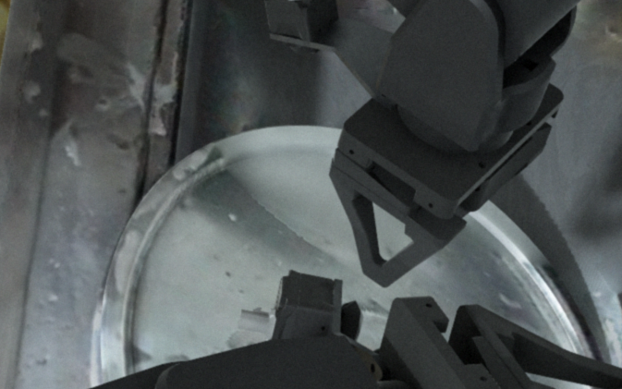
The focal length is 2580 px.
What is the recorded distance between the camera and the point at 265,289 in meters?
1.327

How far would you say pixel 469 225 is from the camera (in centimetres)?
142.7

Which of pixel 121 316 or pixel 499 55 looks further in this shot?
pixel 121 316

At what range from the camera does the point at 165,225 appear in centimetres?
132.4

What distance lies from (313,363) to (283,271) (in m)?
0.439

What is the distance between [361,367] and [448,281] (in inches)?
19.34

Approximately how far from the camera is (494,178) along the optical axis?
3.941 ft

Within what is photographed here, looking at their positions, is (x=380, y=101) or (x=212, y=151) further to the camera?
(x=212, y=151)

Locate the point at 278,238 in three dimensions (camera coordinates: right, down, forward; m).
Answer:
(-0.017, 0.023, 1.349)

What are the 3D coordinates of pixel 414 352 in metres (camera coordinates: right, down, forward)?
(0.037, 0.056, 0.915)

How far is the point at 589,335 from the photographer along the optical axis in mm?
1425

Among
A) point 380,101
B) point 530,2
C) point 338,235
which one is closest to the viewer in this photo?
point 530,2

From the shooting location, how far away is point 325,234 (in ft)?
4.479

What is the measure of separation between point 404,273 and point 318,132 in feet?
0.584

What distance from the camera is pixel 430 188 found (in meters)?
1.168

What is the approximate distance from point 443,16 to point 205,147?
25.9 cm

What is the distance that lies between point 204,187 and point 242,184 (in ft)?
0.075

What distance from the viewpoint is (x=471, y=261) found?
4.629ft

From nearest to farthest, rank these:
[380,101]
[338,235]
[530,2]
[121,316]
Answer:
[530,2] < [380,101] < [121,316] < [338,235]

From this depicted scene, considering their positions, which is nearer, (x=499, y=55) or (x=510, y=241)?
(x=499, y=55)

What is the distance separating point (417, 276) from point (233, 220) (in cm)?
10.9

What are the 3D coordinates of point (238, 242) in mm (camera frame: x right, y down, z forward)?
(-37, 25, 1336)

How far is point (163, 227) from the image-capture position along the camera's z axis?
4.338 feet
